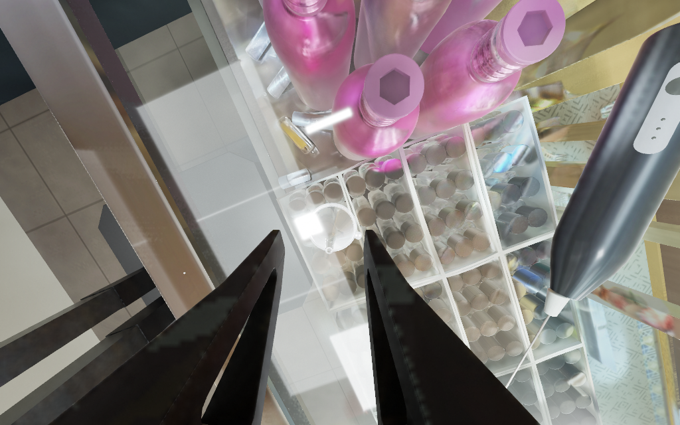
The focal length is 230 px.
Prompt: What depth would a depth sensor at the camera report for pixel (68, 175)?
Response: 40.1 inches.

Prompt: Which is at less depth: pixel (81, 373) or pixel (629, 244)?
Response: Pixel (629, 244).

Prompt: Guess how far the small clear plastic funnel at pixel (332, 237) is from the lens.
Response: 4.5 inches.

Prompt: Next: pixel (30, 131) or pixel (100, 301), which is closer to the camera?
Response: Pixel (100, 301).

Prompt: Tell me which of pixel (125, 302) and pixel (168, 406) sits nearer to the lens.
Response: Pixel (168, 406).

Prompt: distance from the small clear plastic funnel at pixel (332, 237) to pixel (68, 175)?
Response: 58.8 inches.

